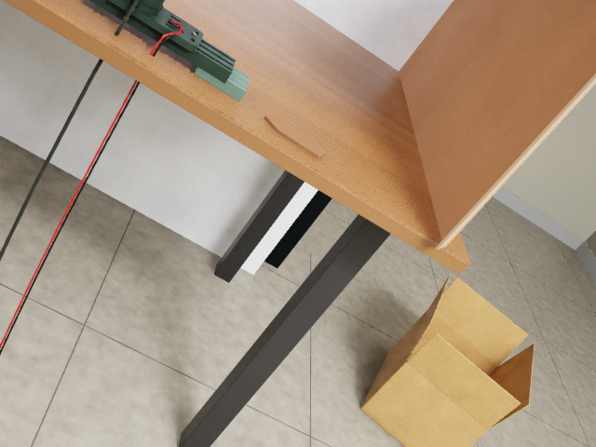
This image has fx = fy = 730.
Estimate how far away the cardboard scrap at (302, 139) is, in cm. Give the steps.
Actual span ≈ 10.1 cm
Opposite edges: (266, 116), (323, 153)
Span in the image = sqrt((323 - 266)^2 + (153 - 116)^2) = 68 px
Depth = focal length * actual span / span in the image = 730 * 10.1 / 68 = 108.4 cm
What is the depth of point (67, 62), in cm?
186.2
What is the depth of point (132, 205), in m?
2.064
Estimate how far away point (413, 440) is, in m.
1.944
